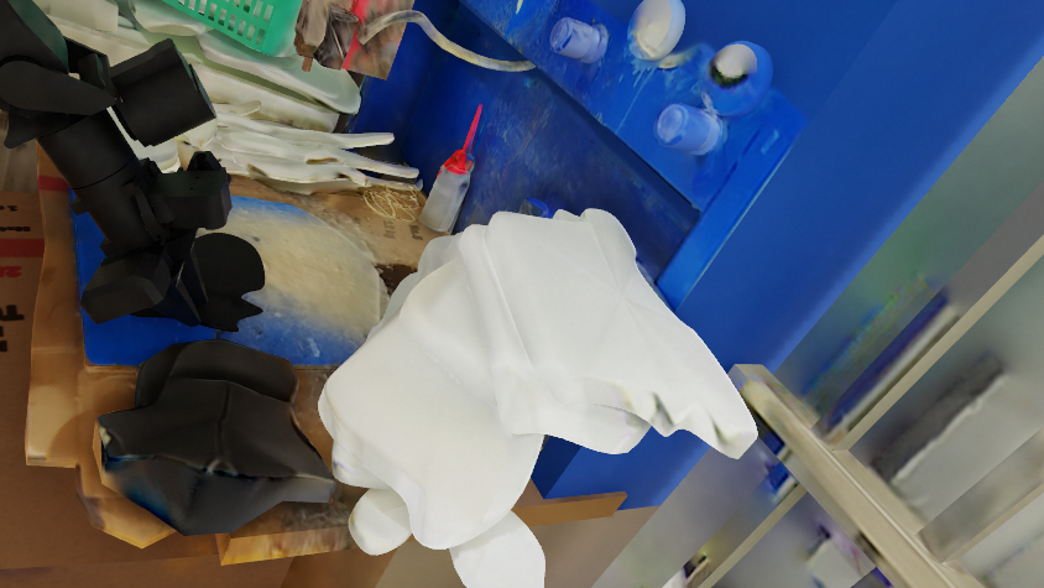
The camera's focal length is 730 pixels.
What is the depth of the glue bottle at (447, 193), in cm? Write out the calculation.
Physical span ≈ 9.2 cm
Edge pixels: (432, 228), (458, 168)
Span in the image = √((458 − 432)² + (228 − 168)²) = 65 px
Depth = focal length × physical span / span in the image = 730 × 9.2 / 65 = 103.3 cm
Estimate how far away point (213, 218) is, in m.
0.592
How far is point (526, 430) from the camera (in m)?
0.482
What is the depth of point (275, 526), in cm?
54.9
